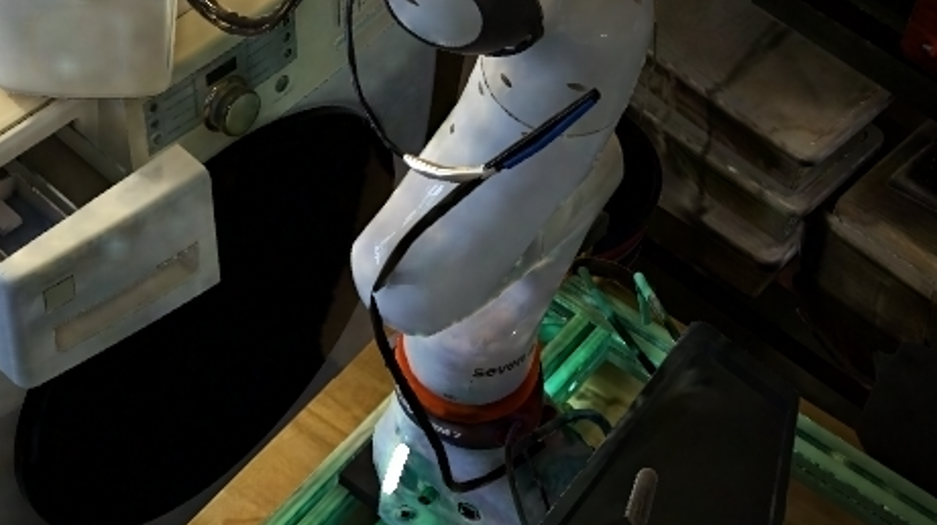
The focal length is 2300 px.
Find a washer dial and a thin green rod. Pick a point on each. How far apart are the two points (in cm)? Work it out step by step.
Washer dial: at (237, 121), depth ≈ 223.7 cm
Thin green rod: at (640, 283), depth ≈ 204.7 cm
Gap in the image plane ≈ 39.2 cm
Depth gap = 223.7 − 204.7 = 19.0 cm
Straight-line distance = √(gap in the image plane² + depth gap²) = √(39.2² + 19.0²) = 43.6 cm
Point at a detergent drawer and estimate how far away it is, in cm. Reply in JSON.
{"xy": [131, 249], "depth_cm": 207.2}
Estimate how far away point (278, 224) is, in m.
2.404
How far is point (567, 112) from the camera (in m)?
1.525
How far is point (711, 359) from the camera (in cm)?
197.1
